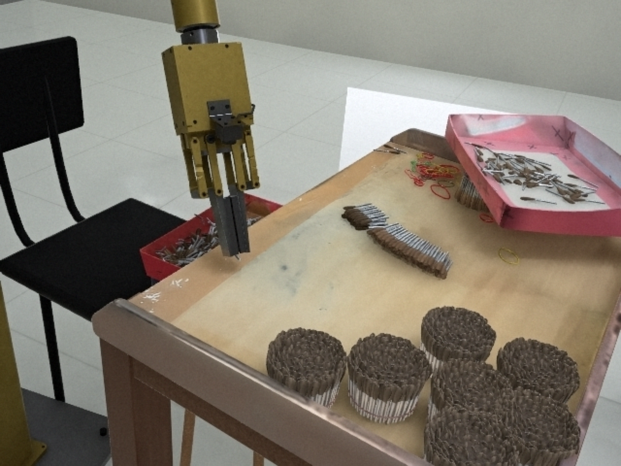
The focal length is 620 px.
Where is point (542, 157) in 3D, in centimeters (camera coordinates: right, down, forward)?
(38.2, -12.4, 102.1)

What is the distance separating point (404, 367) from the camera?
55.6cm

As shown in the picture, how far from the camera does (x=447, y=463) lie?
1.544 feet

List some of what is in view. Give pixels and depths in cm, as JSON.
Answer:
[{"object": "brown bristle bundles", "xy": [531, 422], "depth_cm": 51.9}, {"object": "red box", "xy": [159, 264], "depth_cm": 99.5}]

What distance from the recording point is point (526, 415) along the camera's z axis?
1.726 feet

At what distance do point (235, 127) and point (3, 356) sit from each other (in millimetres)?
768

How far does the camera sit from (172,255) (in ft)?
3.48

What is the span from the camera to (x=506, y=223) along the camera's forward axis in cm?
79.5

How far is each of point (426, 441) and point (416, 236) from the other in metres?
0.38

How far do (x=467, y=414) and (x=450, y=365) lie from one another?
59mm

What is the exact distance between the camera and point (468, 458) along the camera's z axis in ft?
1.58

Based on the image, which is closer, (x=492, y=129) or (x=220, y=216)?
(x=220, y=216)

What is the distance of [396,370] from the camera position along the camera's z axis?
0.56 metres

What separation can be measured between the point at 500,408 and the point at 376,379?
106 millimetres

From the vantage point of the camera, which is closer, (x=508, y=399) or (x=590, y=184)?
(x=508, y=399)

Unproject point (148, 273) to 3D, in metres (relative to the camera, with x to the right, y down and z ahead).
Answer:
(-0.266, 0.066, 1.022)

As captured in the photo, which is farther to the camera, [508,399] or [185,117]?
[185,117]

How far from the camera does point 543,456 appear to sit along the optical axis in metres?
0.49
